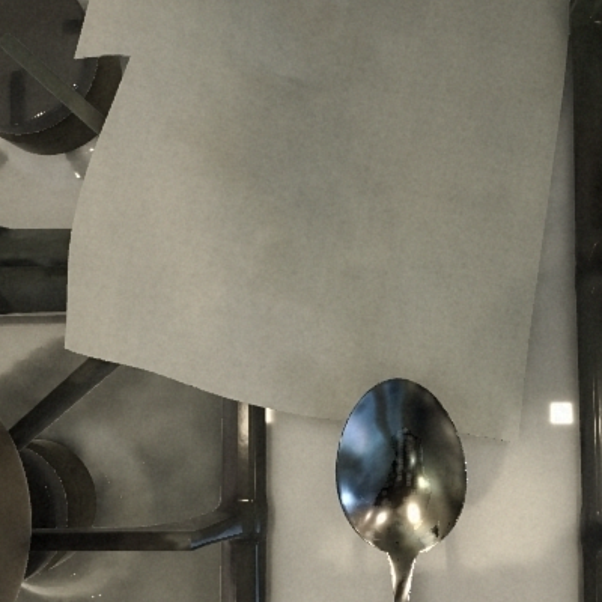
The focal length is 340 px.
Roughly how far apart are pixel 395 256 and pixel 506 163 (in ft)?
0.221

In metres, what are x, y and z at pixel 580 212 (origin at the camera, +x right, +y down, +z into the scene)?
(0.125, -0.038, 0.134)

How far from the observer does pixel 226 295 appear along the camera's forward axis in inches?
5.74

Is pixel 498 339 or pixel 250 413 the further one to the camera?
pixel 250 413

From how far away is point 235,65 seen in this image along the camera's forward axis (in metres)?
0.184

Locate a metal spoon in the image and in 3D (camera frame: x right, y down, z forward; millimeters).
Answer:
[383, 459], at (28, 55, 103)

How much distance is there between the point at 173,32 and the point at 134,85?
0.028m

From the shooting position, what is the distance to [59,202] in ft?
0.866

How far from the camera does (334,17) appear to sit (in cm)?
19.0

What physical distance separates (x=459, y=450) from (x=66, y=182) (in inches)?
10.39

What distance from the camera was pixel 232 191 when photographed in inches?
6.20

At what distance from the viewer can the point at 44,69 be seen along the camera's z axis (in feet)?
0.650

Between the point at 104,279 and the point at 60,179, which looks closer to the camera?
the point at 104,279

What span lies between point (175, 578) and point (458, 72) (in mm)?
293

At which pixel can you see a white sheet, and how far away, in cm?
(342,191), 16.6 cm

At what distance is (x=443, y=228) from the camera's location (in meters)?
0.154

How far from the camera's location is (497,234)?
0.478 ft

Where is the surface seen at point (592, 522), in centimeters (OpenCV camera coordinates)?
(11.8, 9.0, 9.2)

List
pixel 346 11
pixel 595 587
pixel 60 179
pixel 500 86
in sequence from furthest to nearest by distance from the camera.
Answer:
pixel 60 179, pixel 346 11, pixel 500 86, pixel 595 587
